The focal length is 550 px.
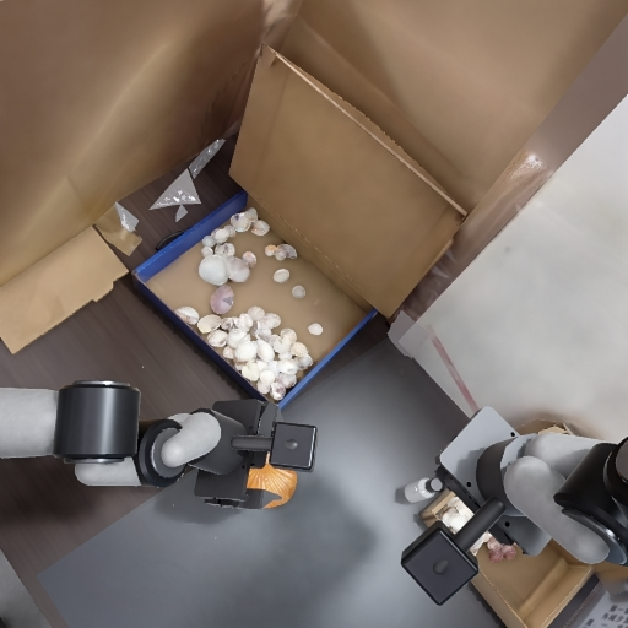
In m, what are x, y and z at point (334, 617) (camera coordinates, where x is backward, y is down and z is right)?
(-0.630, 0.349, 0.023)

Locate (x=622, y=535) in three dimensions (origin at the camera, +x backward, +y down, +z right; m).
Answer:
(-0.306, 0.124, 0.172)

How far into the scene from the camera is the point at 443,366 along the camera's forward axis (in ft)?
2.439

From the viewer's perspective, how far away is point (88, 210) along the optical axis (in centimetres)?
72.5

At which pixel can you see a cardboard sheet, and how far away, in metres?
[86,253], 0.753 metres

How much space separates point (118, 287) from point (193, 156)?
248 mm

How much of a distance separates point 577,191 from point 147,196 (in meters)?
0.594

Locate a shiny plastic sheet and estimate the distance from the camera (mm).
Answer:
[187, 191], 817 mm

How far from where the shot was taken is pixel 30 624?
39.94 inches

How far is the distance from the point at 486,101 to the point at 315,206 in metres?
0.262

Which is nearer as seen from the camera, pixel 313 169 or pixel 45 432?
pixel 45 432

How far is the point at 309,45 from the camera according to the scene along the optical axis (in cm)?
67.9

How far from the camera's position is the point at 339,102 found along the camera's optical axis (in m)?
0.637

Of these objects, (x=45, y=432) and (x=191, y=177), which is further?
(x=191, y=177)

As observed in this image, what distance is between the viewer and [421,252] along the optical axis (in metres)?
0.662

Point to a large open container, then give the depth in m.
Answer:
(390, 209), 0.663 m

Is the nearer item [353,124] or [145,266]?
[353,124]

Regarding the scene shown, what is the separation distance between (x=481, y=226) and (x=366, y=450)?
1.086 feet

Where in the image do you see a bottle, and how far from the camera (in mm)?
(413, 494), 677 mm

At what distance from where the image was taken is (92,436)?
0.418 meters

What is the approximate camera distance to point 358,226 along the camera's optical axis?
27.59 inches

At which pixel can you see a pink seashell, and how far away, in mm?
(220, 303), 753 mm
